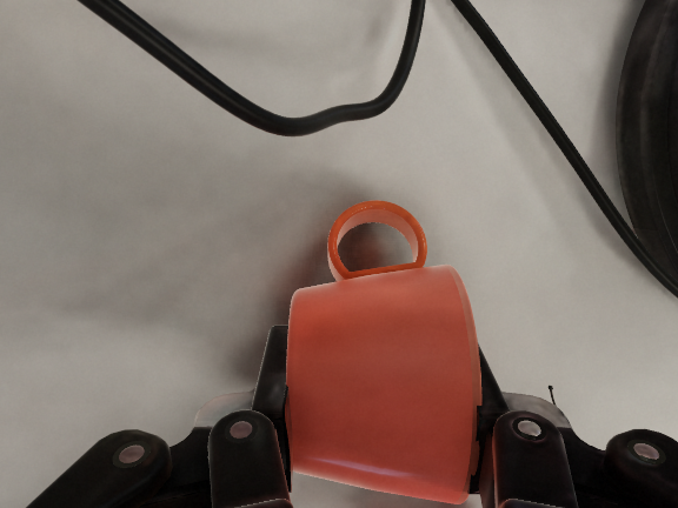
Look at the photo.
<question>What's the range from the camera to the orange cup near (x=399, y=382)?
A. 0.026 m B. 0.068 m C. 0.042 m D. 0.110 m</question>
<answer>D</answer>
<question>Quick one: depth of the surface at (x=595, y=470)?
A. 0.135 m B. 0.189 m C. 0.096 m</question>
<answer>C</answer>
<question>Tell me the distance from the camera to the surface at (x=537, y=62).
A. 0.489 m B. 0.097 m C. 0.166 m D. 0.285 m</question>
<answer>C</answer>
<question>Please compute the straight-line distance between the surface at (x=365, y=207) and the orange cup near (x=399, y=382).
A. 0.053 m B. 0.108 m</question>
<answer>A</answer>
<question>From this vantage point, how far off is the surface at (x=616, y=426)?
A. 0.284 m B. 0.189 m C. 0.428 m D. 0.125 m</question>
<answer>B</answer>
<question>For the log: distance between the surface at (x=595, y=470) and the surface at (x=619, y=289)?
A. 0.153 m B. 0.103 m C. 0.337 m D. 0.227 m</question>
<answer>B</answer>
